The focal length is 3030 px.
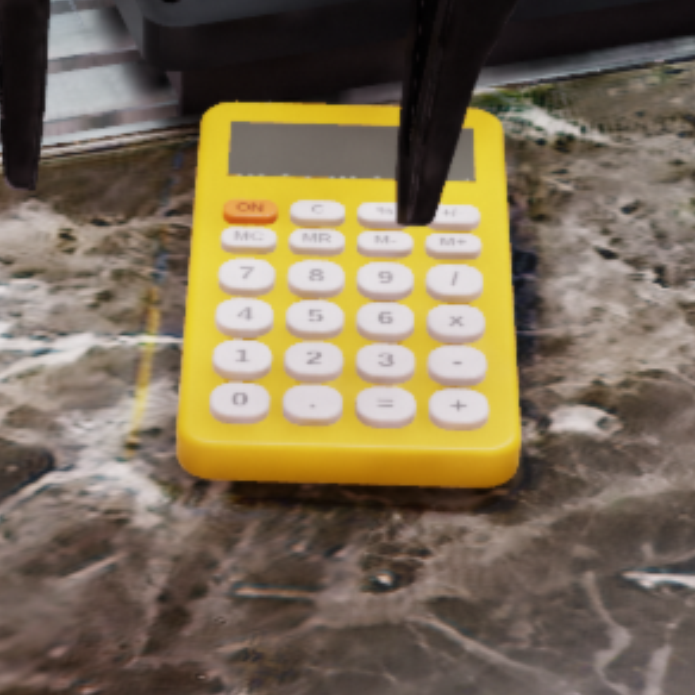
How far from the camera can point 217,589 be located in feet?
2.207

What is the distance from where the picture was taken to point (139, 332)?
2.450 ft

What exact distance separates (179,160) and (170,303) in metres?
0.064

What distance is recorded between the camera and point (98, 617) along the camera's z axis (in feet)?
2.178

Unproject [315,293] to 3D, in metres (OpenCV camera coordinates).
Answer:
(-0.008, -0.013, 0.740)

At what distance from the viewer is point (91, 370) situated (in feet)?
2.408

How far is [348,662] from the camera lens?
655 millimetres

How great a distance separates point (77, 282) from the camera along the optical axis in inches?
30.01

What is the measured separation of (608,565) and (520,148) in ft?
0.554

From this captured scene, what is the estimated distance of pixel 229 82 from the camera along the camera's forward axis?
2.725 ft

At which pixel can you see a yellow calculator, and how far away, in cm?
[401, 355], 71.9 cm

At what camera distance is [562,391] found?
28.87 inches

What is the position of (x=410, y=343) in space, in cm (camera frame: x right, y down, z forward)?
(1.5, -0.1, 72.7)
